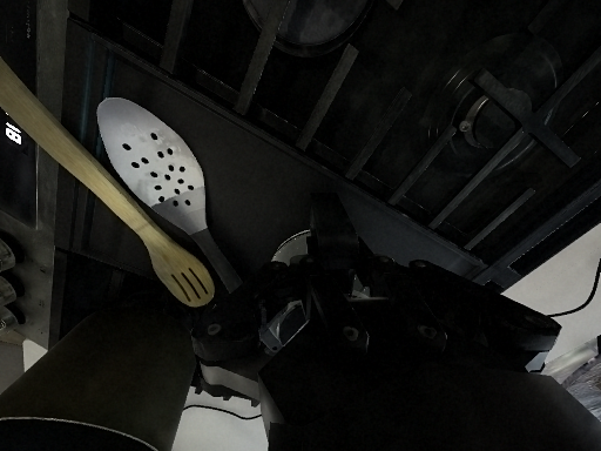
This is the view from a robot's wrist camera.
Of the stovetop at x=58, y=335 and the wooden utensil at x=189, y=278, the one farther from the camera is the stovetop.
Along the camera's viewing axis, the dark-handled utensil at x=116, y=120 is 18.3 cm out.
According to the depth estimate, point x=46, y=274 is 29.8 cm from the camera.
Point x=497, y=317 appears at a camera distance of 8.3 cm.
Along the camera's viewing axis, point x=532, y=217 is 26.7 cm out.
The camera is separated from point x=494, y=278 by 29.5 cm.
